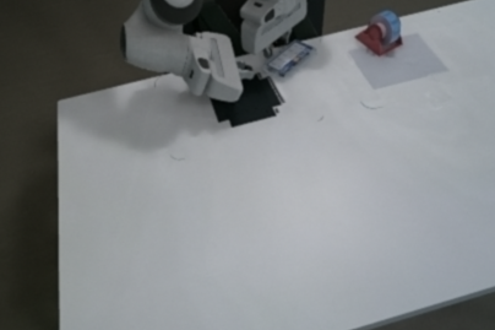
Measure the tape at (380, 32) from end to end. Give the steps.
True size ≈ 9.2 cm
Opposite edges: (370, 21), (397, 47)
Size in the image = √((397 - 370)² + (47 - 21)²) = 37 px
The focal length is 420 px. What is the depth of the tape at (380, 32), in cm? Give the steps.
Distance from the camera = focal length · true size / size in the image = 420 · 9.2 / 37 = 104.4 cm
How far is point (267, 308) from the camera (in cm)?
66.9
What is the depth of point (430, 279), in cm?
67.1
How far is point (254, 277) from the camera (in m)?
0.702
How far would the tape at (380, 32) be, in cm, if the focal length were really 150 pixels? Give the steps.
Distance from the camera = focal length · true size / size in the image = 150 · 9.2 / 37 = 37.3 cm
